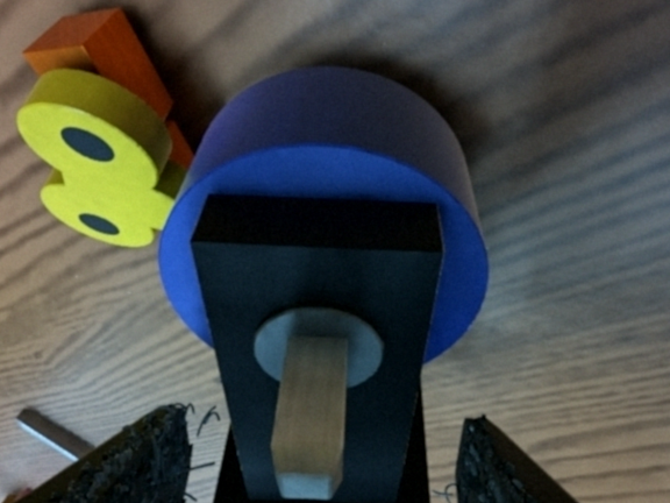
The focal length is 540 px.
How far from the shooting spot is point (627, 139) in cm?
9.0

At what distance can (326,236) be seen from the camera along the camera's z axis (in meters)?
0.065

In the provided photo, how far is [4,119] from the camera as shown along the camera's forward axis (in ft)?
0.446

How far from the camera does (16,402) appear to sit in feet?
0.854

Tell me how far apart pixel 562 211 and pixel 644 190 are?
1.4cm

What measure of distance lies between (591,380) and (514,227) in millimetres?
49

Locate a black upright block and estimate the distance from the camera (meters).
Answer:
(272, 202), 0.070 meters

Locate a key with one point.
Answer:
(120,151)

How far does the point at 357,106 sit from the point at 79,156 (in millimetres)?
55

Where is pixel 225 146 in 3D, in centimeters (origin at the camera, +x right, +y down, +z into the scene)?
(-1.5, -1.4, 7.5)

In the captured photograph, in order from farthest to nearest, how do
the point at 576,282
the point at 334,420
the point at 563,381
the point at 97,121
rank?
1. the point at 563,381
2. the point at 576,282
3. the point at 97,121
4. the point at 334,420

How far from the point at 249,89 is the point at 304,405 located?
0.167ft

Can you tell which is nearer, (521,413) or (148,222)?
(148,222)

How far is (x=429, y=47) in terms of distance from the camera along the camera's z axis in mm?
92

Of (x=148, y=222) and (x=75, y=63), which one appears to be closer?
(x=75, y=63)

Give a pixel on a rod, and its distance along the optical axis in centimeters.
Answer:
(59, 438), 26.0 centimeters

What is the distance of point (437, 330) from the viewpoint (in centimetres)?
8.8

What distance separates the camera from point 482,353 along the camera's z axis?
0.445 feet

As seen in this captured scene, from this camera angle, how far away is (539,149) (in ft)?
0.317

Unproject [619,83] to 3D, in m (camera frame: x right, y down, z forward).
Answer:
(0.045, -0.026, 0.085)
